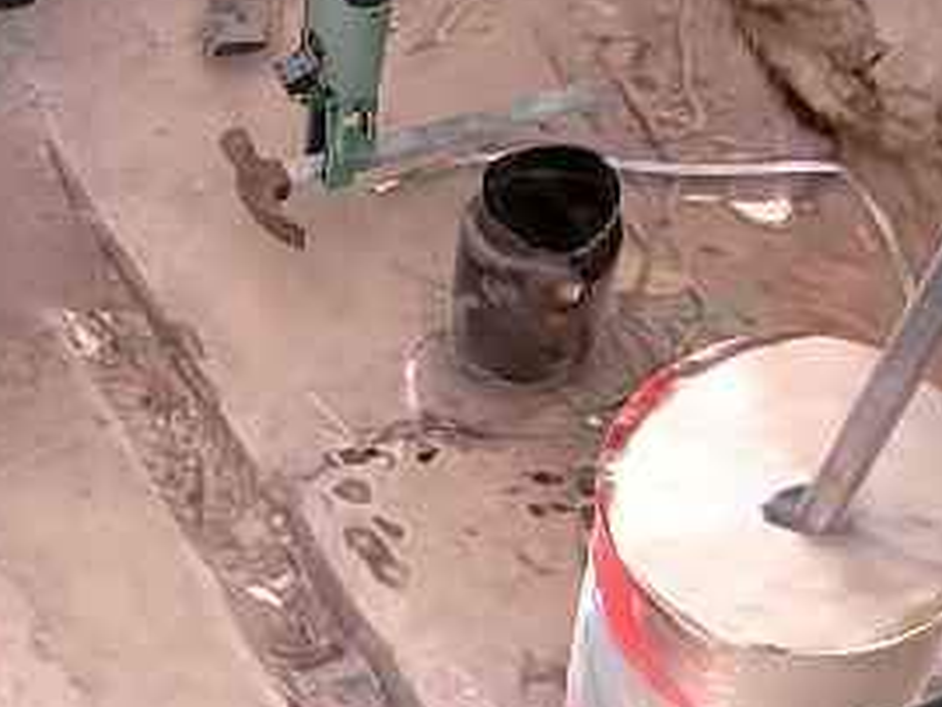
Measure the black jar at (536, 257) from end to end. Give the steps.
Actual size ≈ 19.7 cm
Opposite edges: (521, 384), (551, 143)
Size in pixels = √((551 − 521)² + (384 − 143)²) = 243 px
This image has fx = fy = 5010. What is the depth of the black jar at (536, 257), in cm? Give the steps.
Depth = focal length × actual size ÷ size in pixels = 5010 × 19.7 ÷ 243 = 406.2 cm
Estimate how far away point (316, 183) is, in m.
4.088
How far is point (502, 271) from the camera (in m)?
3.928
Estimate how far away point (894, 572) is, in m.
3.480
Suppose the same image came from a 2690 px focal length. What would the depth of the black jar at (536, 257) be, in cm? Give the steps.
Depth = focal length × actual size ÷ size in pixels = 2690 × 19.7 ÷ 243 = 218.1 cm
